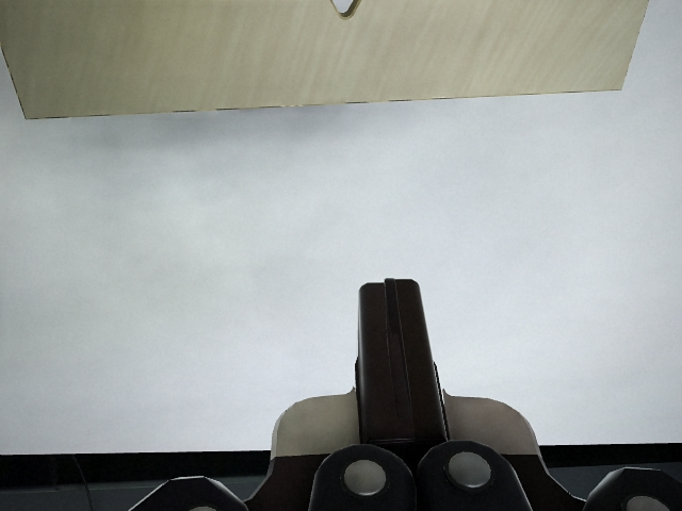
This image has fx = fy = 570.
(1) For the spot at pixel (x=310, y=401) and the spot at pixel (x=313, y=215), which is farther from the camera?
Solution: spot at pixel (x=313, y=215)
(2) If I'm looking through this camera, how far away is the spot at pixel (x=279, y=495), in cm? No need to be exact. Leave out the unit.
Solution: 7
(3) What is the true 3D distance from the spot at pixel (x=600, y=231) to the spot at pixel (x=344, y=287), in cm? No need to be exact. Leave out the unit.
Solution: 15
(4) Which has the larger depth value, the spot at pixel (x=494, y=61) or the spot at pixel (x=344, y=287)?
Solution: spot at pixel (x=344, y=287)
(5) Depth reading at the spot at pixel (x=477, y=412), in cm? No need to be exact. Leave out the unit.
Solution: 8
(6) how about the spot at pixel (x=600, y=231), is it farther than 20 cm from the camera
Solution: Yep.
(7) How far apart are the spot at pixel (x=477, y=412) and the spot at pixel (x=279, y=495) in real space, point to point, in cm? No need to be exact. Leave out the unit.
Solution: 3
